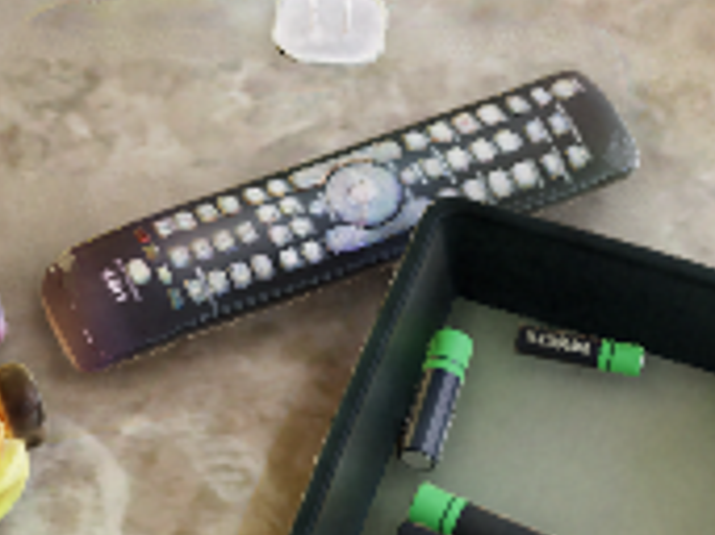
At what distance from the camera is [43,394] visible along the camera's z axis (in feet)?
4.767

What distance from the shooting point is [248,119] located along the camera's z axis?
151.5cm

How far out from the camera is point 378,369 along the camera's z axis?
1404 millimetres

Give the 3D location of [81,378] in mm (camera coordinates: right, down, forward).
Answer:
(-95, 38, 1457)

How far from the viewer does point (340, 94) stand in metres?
1.522

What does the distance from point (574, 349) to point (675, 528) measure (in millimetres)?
73

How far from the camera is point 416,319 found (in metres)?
1.431

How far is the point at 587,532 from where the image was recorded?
1.419 metres

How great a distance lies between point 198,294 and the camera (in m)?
1.445

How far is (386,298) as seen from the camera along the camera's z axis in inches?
55.72

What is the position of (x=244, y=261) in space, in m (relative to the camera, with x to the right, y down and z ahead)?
(-0.039, -0.002, 1.453)
